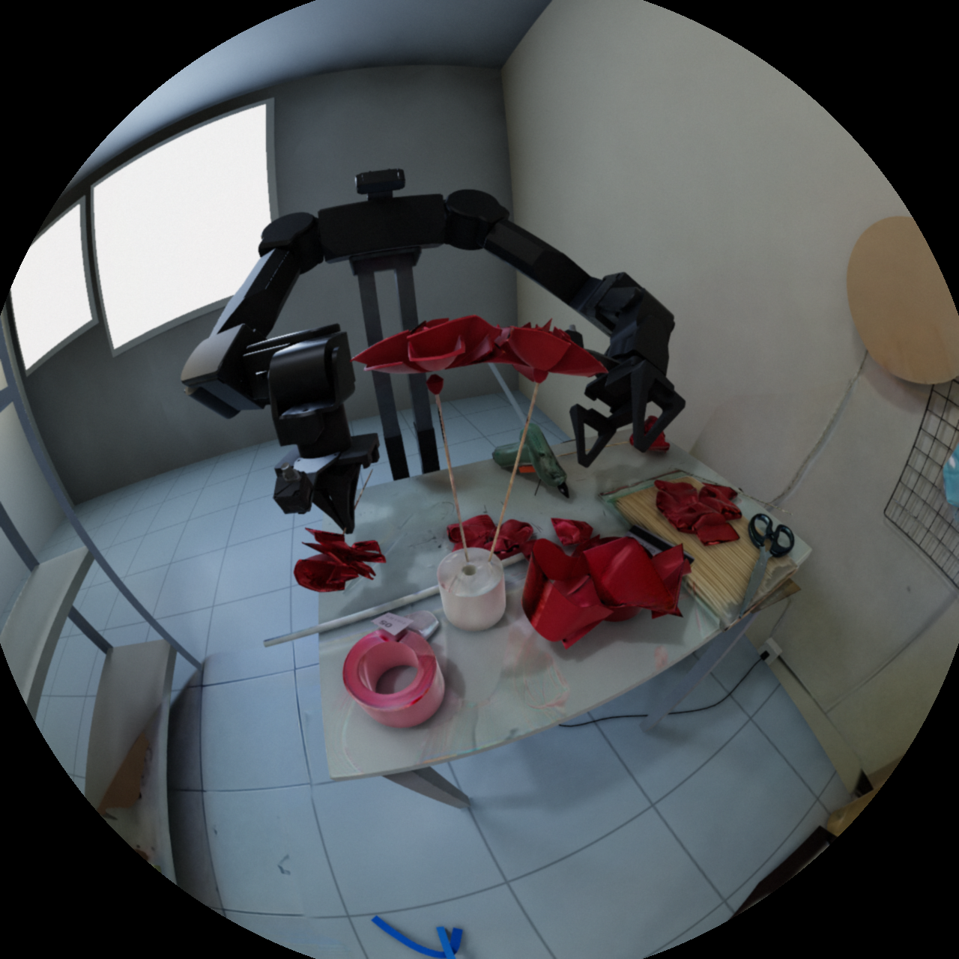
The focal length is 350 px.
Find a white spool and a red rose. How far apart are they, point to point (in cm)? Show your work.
White spool: at (464, 594), depth ≈ 27.5 cm
Red rose: at (334, 557), depth ≈ 27.7 cm
Gap across the image ≈ 11.5 cm
Depth gap = 27.7 - 27.5 = 0.2 cm
Straight-line distance = √(gap across the image² + depth gap²) = √(11.5² + 0.2²) = 11.5 cm
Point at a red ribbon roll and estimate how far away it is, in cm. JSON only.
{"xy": [607, 578], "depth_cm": 24.9}
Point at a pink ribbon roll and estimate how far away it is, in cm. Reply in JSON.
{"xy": [401, 644], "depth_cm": 25.1}
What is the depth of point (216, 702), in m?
0.772
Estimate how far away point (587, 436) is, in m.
1.898
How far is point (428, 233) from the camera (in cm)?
59.6
